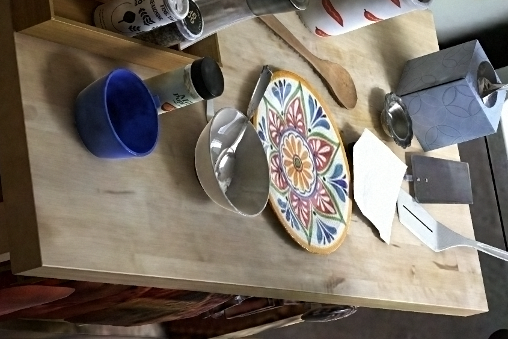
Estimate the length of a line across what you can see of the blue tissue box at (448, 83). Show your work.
Actual size ≈ 15.7 cm
Edge pixels: (438, 51), (466, 140)
Size in pixels = √((466 − 438)² + (140 − 51)²) = 93 px
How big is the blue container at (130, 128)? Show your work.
Actual size ≈ 10.6 cm
Edge pixels: (117, 68), (117, 158)
Size in pixels = 158 − 68 = 90 px
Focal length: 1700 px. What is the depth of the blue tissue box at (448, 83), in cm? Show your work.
Depth = focal length × actual size / size in pixels = 1700 × 15.7 / 93 = 287.0 cm
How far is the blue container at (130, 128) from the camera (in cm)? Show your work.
Depth = focal length × actual size / size in pixels = 1700 × 10.6 / 90 = 200.2 cm
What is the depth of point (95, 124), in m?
1.96
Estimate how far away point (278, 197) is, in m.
2.31
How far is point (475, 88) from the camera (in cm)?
270.0
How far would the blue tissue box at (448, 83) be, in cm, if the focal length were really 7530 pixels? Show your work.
Depth = focal length × actual size / size in pixels = 7530 × 15.7 / 93 = 1271.2 cm
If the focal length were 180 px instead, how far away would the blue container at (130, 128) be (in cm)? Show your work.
Depth = focal length × actual size / size in pixels = 180 × 10.6 / 90 = 21.2 cm
